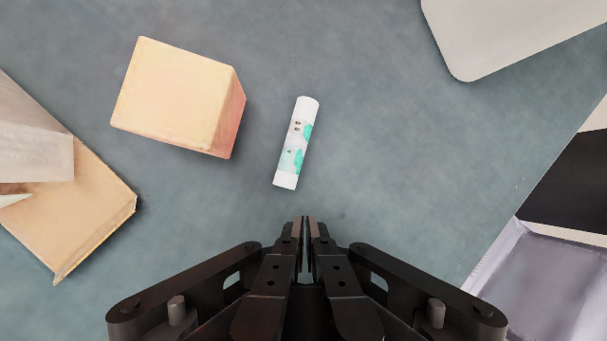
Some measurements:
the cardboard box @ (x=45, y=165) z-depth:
17 centimeters.
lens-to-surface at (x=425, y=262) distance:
24 centimeters.
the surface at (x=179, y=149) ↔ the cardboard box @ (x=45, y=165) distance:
10 centimeters.
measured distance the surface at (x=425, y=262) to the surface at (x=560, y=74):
31 centimeters.
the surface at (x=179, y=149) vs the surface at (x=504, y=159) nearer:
The surface at (x=179, y=149).
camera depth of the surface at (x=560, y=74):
28 centimeters.
